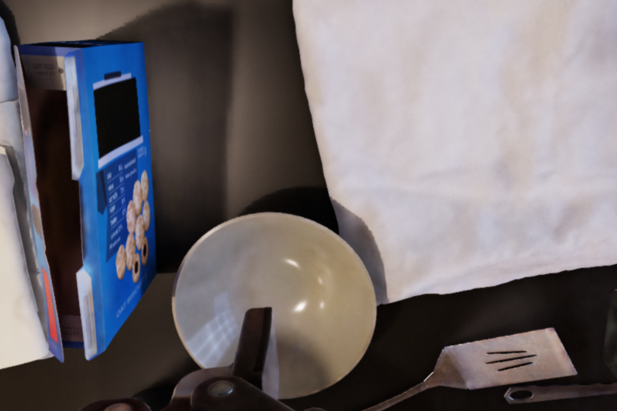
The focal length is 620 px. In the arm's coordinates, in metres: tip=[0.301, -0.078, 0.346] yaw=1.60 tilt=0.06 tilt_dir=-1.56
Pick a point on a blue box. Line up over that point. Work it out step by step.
Blue box: at (110, 213)
Where the gripper would land: (376, 126)
Error right in the picture ≈ -0.184 m
Error up in the picture ≈ -0.035 m
Picture right, in the arm's axes = (cos(yaw), sin(yaw)) = (cos(1.60), sin(1.60)) = (-0.029, 1.000)
Picture up, in the arm's axes = (-sin(yaw), cos(yaw)) = (-1.000, -0.029)
Move = error right * picture right + error up * picture up = -0.184 * (-0.029, 1.000) + (-0.035) * (-1.000, -0.029) = (0.040, -0.183) m
Goal = tip + move = (0.301, -0.078) + (0.040, -0.183) = (0.341, -0.261) m
Length of the move = sqrt(0.040^2 + (-0.183)^2) = 0.187 m
Lined up before the move (within 0.02 m)? 0.187 >= 0.02, so no
